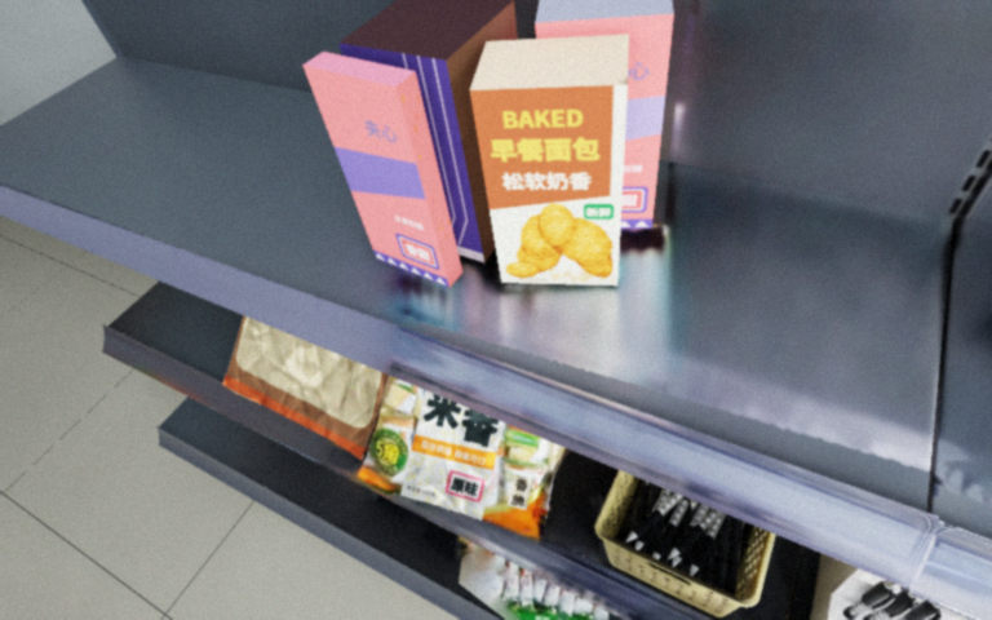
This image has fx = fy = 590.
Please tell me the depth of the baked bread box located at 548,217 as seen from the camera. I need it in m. 0.473 meters
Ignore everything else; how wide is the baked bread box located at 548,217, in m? 0.104 meters
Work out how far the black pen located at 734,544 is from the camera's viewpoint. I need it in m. 0.676 meters
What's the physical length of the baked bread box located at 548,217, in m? 0.200 meters
